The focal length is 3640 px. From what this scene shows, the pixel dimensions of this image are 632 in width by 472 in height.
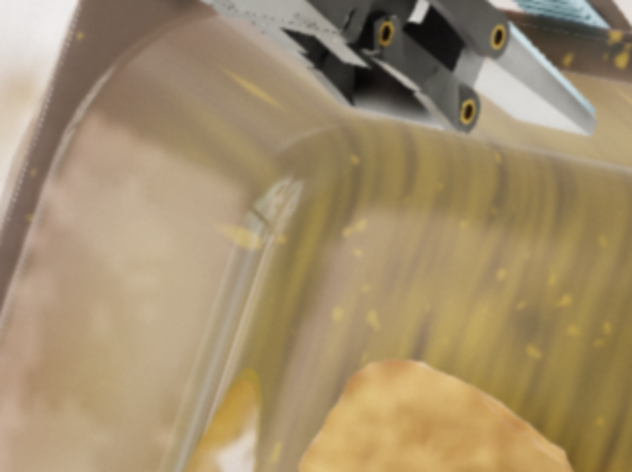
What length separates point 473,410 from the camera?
993 mm

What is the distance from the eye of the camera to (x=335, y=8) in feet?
2.676

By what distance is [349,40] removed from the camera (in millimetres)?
825

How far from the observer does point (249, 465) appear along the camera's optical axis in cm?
106.3

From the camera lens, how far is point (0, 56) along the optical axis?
106.1cm

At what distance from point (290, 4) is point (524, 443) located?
0.685ft

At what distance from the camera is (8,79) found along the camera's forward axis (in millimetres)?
1073

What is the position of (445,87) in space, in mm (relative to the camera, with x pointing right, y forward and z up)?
(31, 866, 35)

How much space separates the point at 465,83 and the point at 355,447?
0.165 meters

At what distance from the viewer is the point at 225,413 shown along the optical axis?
106.9cm

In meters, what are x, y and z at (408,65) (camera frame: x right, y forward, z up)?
(0.022, 0.851, 0.040)

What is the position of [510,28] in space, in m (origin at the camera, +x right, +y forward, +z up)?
(0.048, 0.897, 0.051)

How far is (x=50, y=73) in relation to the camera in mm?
1102

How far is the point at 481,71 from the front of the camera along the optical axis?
2.982ft
